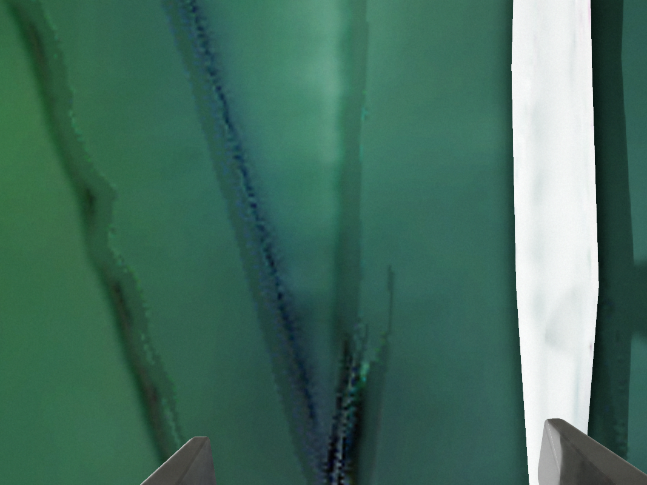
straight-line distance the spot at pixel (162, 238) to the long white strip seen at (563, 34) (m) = 0.13
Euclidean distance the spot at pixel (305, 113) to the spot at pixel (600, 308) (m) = 0.10
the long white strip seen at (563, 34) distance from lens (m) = 0.16
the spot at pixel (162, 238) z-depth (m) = 0.18
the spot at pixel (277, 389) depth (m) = 0.18
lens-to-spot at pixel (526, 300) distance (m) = 0.17
